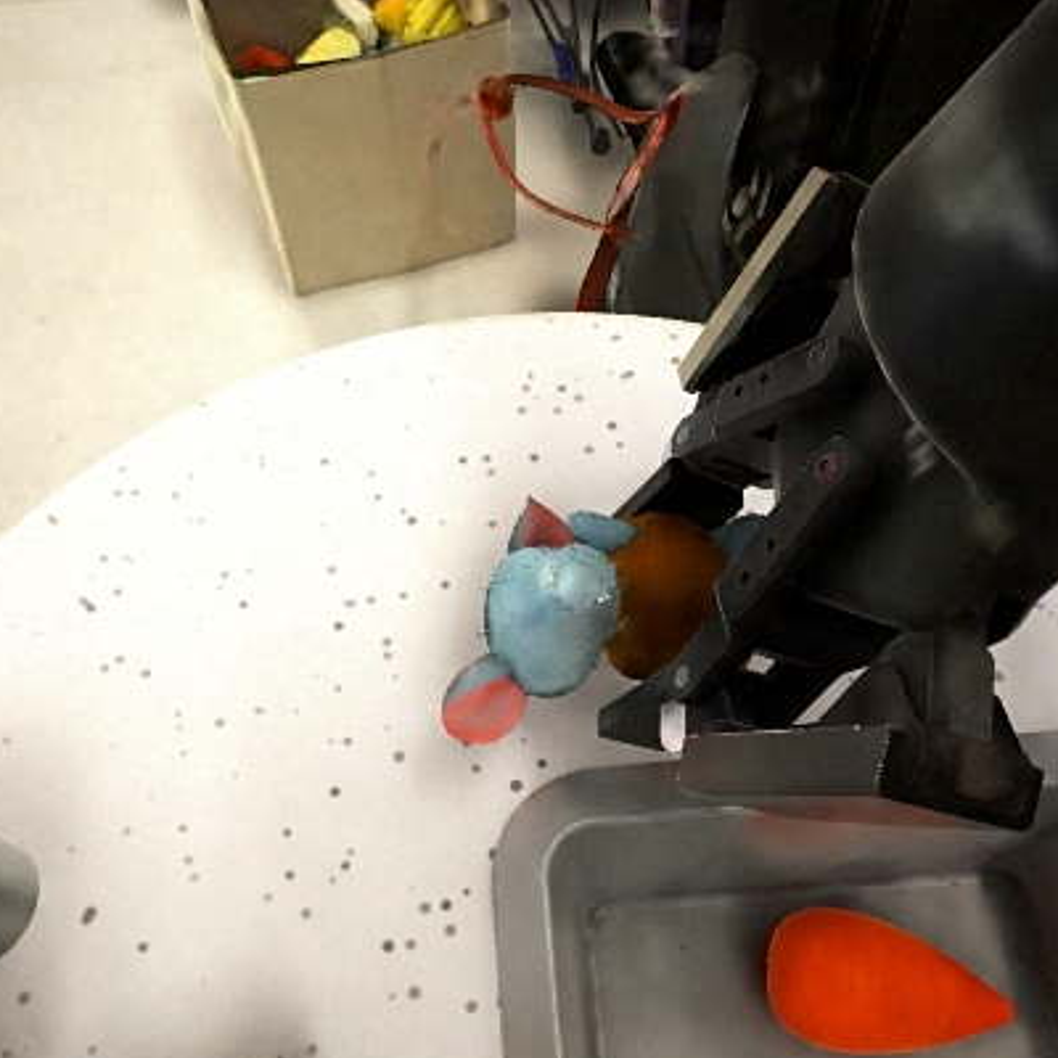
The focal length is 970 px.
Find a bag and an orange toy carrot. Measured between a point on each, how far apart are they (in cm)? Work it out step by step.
Bag: at (673, 117), depth: about 77.1 cm
Orange toy carrot: at (932, 995), depth: about 27.1 cm
Difference across the image: about 47.8 cm
Depth difference = 77.1 - 27.1 = 50.0 cm
Total distance = sqrt(difference across the image^2 + depth difference^2) = sqrt(47.8^2 + 50.0^2) = 69.2 cm
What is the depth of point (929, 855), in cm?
29.7
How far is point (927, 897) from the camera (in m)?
0.309
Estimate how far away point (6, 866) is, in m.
0.128
